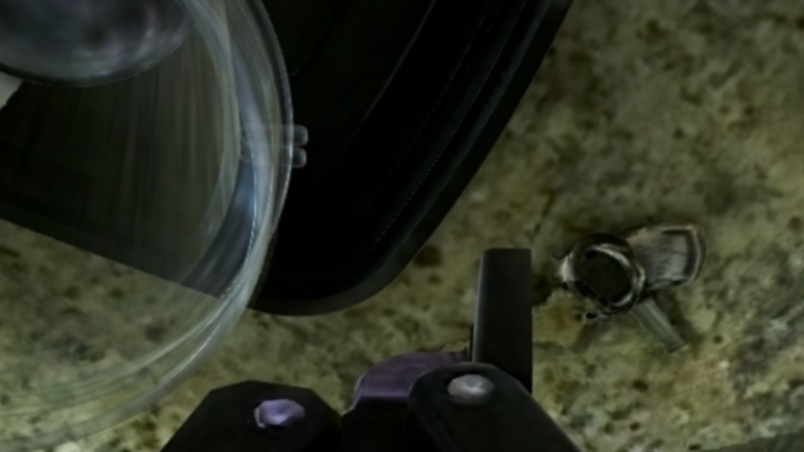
**Where do I need to move, side to side and up and down, to be pointing at the point at 80,25? Report lengths in cm.**
Slide 14.7 centimetres left and 0.3 centimetres up.

**What's the straight-line gap from fingertip to the point at 515,183? Report lengths in cm.**
The fingertips are 21.1 centimetres from the point at 515,183.

**The point at 726,295: nearer than 60 centimetres to the end effector's fingertips?**
yes

**how far in front of the tool tip is the point at 80,25, along the approach
Report lengths in cm.**
It's 15.7 centimetres.

